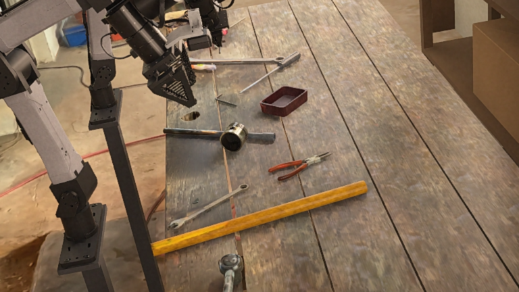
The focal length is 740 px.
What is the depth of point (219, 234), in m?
1.42
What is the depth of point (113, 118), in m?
1.96
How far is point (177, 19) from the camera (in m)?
1.35
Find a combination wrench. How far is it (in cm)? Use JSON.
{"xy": [277, 59], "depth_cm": 215.6}
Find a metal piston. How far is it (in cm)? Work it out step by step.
Position in the image: (230, 141)
Opposite edges: (225, 149), (242, 124)
Apparent size = sqrt((242 - 225)^2 + (149 - 124)^2) = 30 px
Physical size ≈ 7.1 cm
Distance from the camera = focal length * physical size / apparent size = 740 * 7.1 / 30 = 175.1 cm
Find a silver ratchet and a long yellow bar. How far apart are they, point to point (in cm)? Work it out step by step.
Silver ratchet: pixel (231, 265), depth ≈ 127.9 cm
Long yellow bar: pixel (183, 242), depth ≈ 140.3 cm
Gap in the image plane ≈ 9.9 cm
Depth gap = 140.3 - 127.9 = 12.4 cm
Straight-line distance = sqrt(gap in the image plane^2 + depth gap^2) = sqrt(9.9^2 + 12.4^2) = 15.9 cm
